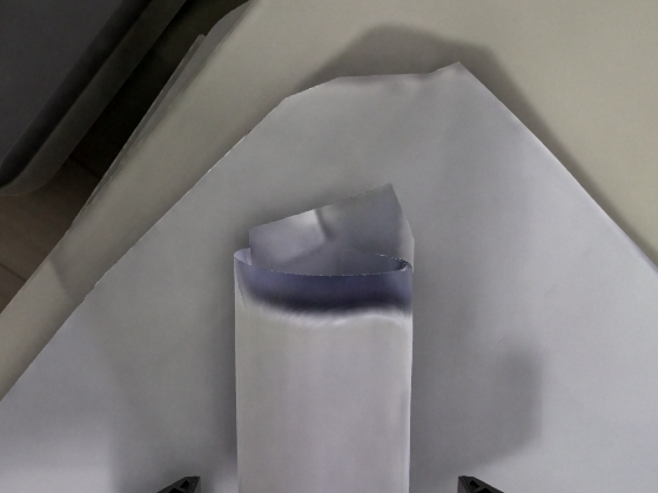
Seen from the camera, the spot at (629, 445) lies at a depth of 8.7 in.
Going straight from the spot at (441, 409) to the spot at (629, 445) covers 2.9 in.
The 3D distance between the spot at (613, 342) and the spot at (54, 420) comes to 7.2 in.
In camera coordinates, the spot at (441, 409) has a depth of 8.2 in.
The camera sees the spot at (389, 132) at a depth of 7.5 in.
The spot at (447, 174) appears at a camera distance of 7.7 in.
